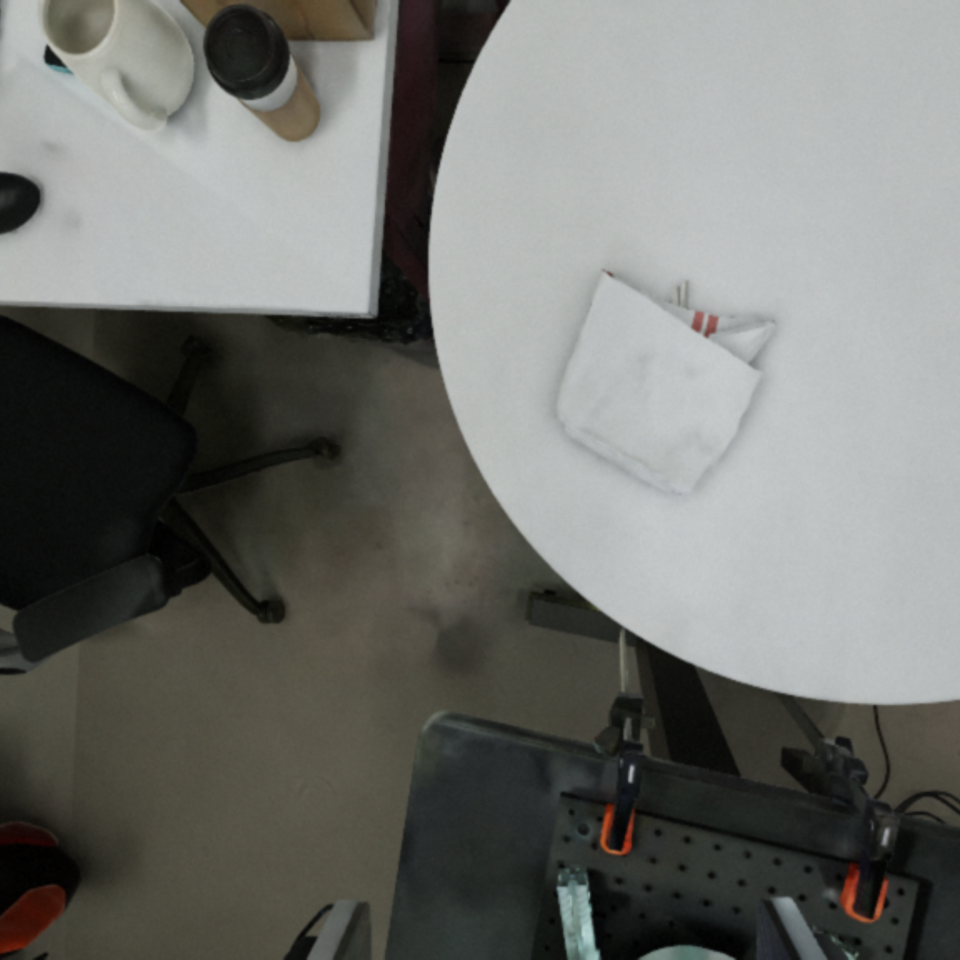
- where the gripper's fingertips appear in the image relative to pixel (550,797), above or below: below
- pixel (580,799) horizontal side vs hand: right
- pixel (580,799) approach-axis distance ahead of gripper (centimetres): 38.5
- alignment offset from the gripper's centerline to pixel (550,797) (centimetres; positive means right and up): (0.5, -18.3)
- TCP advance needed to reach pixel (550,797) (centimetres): 39.3
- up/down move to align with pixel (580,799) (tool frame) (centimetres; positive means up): -18.0
